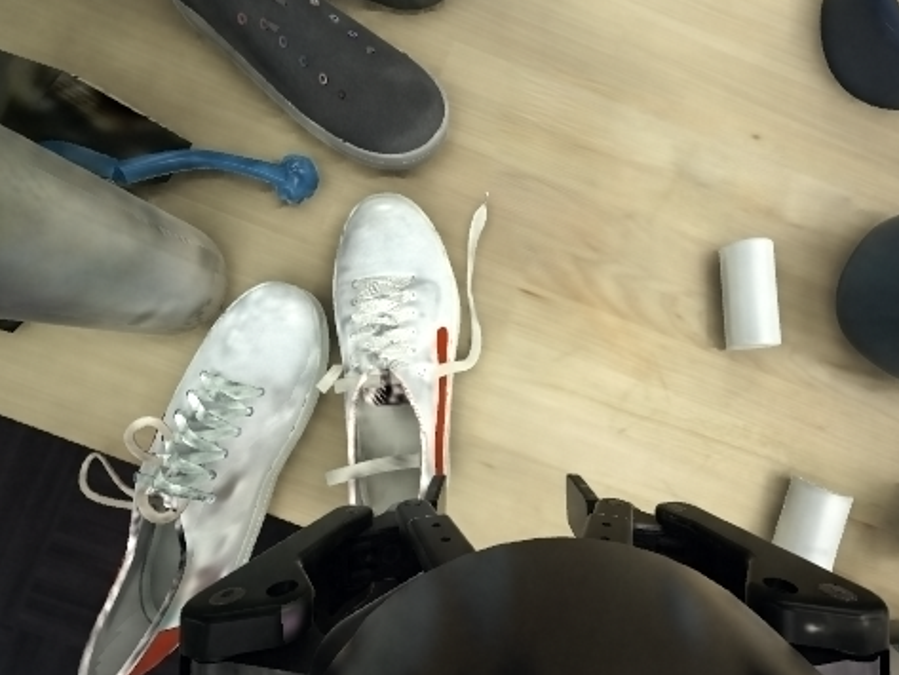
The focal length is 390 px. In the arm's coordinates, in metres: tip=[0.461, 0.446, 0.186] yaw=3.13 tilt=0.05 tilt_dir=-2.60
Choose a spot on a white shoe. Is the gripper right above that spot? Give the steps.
White shoe: pixel (251, 400)
Spot straight below the gripper: (491, 447)
Gap right in the image ~ -0.154 m
Gap up in the image ~ 0.039 m
Image right, in the arm's axes = (cos(yaw), sin(yaw)) = (cos(3.13), sin(3.13)) = (-1.000, 0.012)
Image up, in the arm's axes = (-sin(yaw), cos(yaw)) = (-0.012, -1.000)
Move = gap right * image right + gap up * image up = -0.154 * (-1.000, 0.012) + 0.039 * (-0.012, -1.000) = (0.154, -0.041) m
Goal = tip + move = (0.461, 0.446) + (0.154, -0.041) = (0.615, 0.405) m
Distance to move = sqrt(0.154**2 + (-0.041)**2) = 0.159 m
Lined up (within 0.02 m)? 0.159 >= 0.02, so no
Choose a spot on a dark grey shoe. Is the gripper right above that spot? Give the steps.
Dark grey shoe: pixel (291, 38)
Spot straight below the gripper: (491, 447)
Gap right in the image ~ -0.135 m
Gap up in the image ~ 0.273 m
Image right, in the arm's axes = (cos(yaw), sin(yaw)) = (cos(3.13), sin(3.13)) = (-1.000, 0.012)
Image up, in the arm's axes = (-sin(yaw), cos(yaw)) = (-0.012, -1.000)
Move = gap right * image right + gap up * image up = -0.135 * (-1.000, 0.012) + 0.273 * (-0.012, -1.000) = (0.132, -0.275) m
Goal = tip + move = (0.461, 0.446) + (0.132, -0.275) = (0.593, 0.171) m
Distance to move = sqrt(0.132**2 + (-0.275)**2) = 0.305 m
Lined up (within 0.02 m)? 0.305 >= 0.02, so no
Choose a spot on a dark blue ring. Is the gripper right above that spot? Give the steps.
Dark blue ring: pixel (884, 73)
Spot straight below the gripper: (491, 447)
Gap right in the image ~ 0.306 m
Gap up in the image ~ 0.294 m
Image right, in the arm's axes = (cos(yaw), sin(yaw)) = (cos(3.13), sin(3.13)) = (-1.000, 0.012)
Image up, in the arm's axes = (-sin(yaw), cos(yaw)) = (-0.012, -1.000)
Move = gap right * image right + gap up * image up = 0.306 * (-1.000, 0.012) + 0.294 * (-0.012, -1.000) = (-0.310, -0.290) m
Goal = tip + move = (0.461, 0.446) + (-0.310, -0.290) = (0.151, 0.156) m
Distance to move = sqrt((-0.310)**2 + (-0.290)**2) = 0.424 m
Lined up (within 0.02 m)? 0.424 >= 0.02, so no
